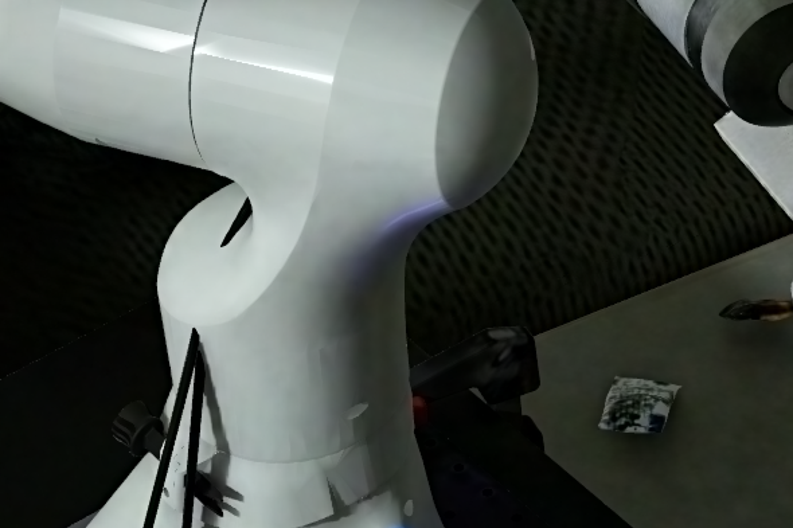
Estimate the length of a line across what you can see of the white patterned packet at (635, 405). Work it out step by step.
True size ≈ 4.4 cm
Edge pixels: (605, 402), (669, 409)
Size in pixels = sqrt((669 - 605)^2 + (409 - 402)^2) = 64 px
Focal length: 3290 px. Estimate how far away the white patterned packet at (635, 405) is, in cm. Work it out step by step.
Depth = focal length * true size / size in pixels = 3290 * 4.4 / 64 = 226.2 cm
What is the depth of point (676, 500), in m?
2.180
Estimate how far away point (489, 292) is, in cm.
238.9
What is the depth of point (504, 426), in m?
1.820
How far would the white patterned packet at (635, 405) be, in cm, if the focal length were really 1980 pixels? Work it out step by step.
Depth = focal length * true size / size in pixels = 1980 * 4.4 / 64 = 136.1 cm
